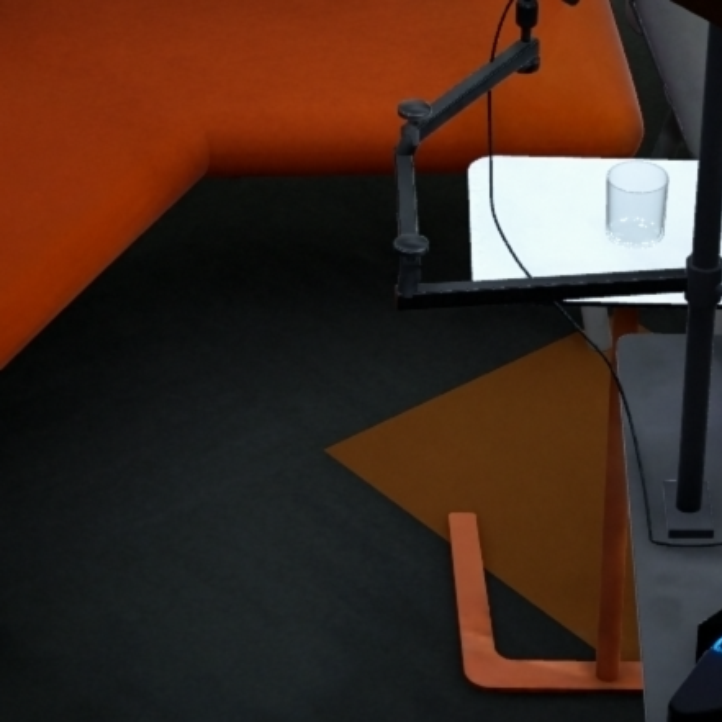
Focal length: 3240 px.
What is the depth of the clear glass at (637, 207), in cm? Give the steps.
True size ~ 11.8 cm
Opposite edges: (637, 160), (637, 248)
Apparent size = 248 - 160 = 88 px
Depth = focal length * true size / apparent size = 3240 * 11.8 / 88 = 434.5 cm
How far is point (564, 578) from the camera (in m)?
4.679
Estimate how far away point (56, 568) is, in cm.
467.0
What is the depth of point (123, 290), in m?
5.276
